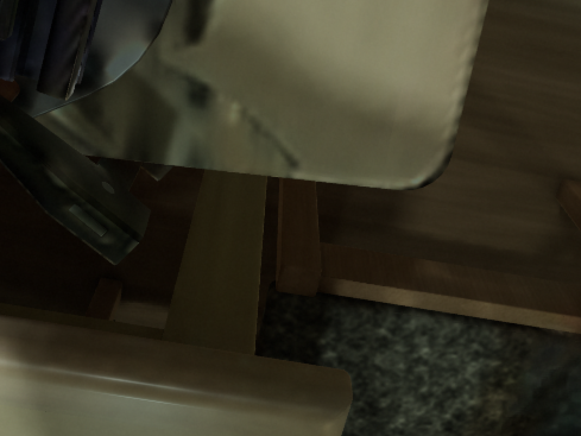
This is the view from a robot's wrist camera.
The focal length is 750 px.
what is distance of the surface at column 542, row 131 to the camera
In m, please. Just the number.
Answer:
1.099
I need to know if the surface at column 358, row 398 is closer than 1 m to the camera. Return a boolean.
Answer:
true
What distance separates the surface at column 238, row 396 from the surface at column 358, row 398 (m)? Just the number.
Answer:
0.456
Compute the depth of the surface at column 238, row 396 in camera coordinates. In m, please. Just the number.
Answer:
0.351
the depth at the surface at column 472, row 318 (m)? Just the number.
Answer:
0.749
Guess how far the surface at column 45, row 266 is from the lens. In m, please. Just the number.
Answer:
1.209
